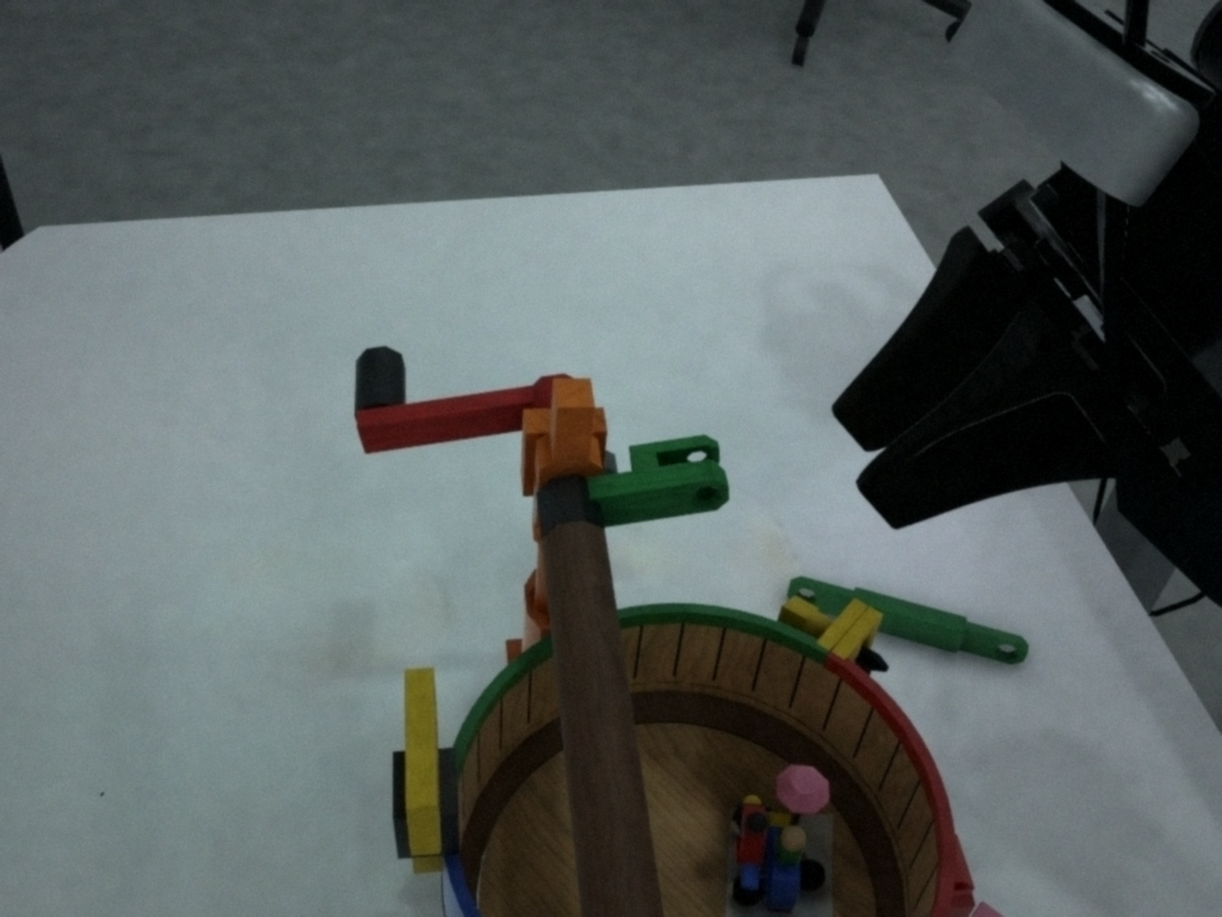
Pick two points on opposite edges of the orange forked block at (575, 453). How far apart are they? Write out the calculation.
True size ≈ 2.5 cm
Edge pixels: (536, 453), (600, 453)
Apparent size = 600 − 536 = 64 px
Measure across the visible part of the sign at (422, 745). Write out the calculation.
True size ≈ 6.2 cm
Edge pixels: (420, 668), (427, 857)
Apparent size = √((427 − 420)² + (857 − 668)²) = 189 px
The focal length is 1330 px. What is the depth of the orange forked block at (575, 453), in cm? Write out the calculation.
Distance from the camera = focal length × true size / apparent size = 1330 × 2.5 / 64 = 52.0 cm
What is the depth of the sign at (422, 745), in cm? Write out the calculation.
Distance from the camera = focal length × true size / apparent size = 1330 × 6.2 / 189 = 43.6 cm
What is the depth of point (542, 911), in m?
0.54
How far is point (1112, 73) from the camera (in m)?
0.31
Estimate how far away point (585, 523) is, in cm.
48.7
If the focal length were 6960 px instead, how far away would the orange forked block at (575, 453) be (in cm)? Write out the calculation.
Distance from the camera = focal length × true size / apparent size = 6960 × 2.5 / 64 = 271.9 cm
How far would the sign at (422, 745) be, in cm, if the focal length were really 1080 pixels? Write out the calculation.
Distance from the camera = focal length × true size / apparent size = 1080 × 6.2 / 189 = 35.4 cm
